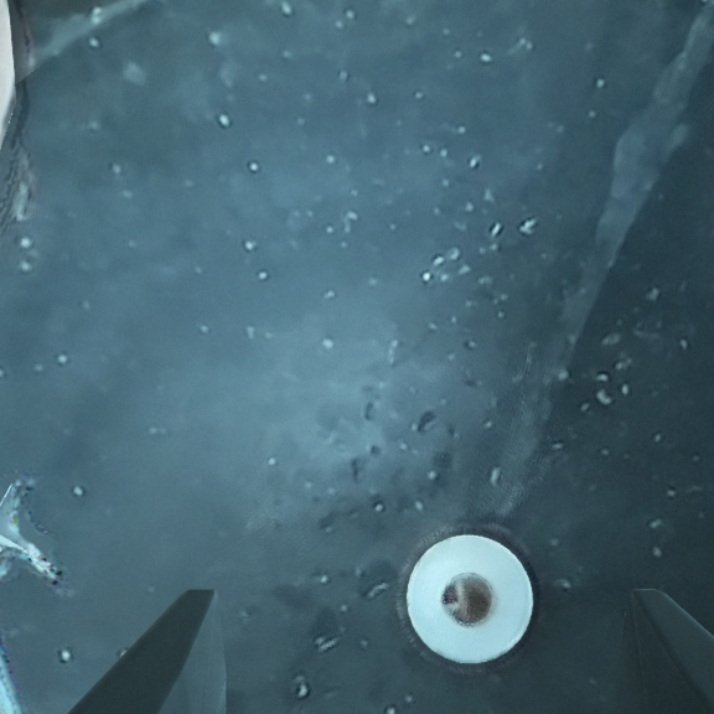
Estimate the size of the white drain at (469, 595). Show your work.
True size ≈ 6.0 cm
Opposite edges: (469, 535), (469, 663)
Size in pixels = 663 − 535 = 128 px
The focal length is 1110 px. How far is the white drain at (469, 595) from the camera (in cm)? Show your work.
Distance = focal length × true size ÷ size in pixels = 1110 × 6.0 ÷ 128 = 52.0 cm
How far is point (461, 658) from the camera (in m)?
0.51
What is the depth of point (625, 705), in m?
0.11
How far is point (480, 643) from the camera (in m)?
0.52
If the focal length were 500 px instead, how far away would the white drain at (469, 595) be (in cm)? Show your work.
Distance = focal length × true size ÷ size in pixels = 500 × 6.0 ÷ 128 = 23.4 cm
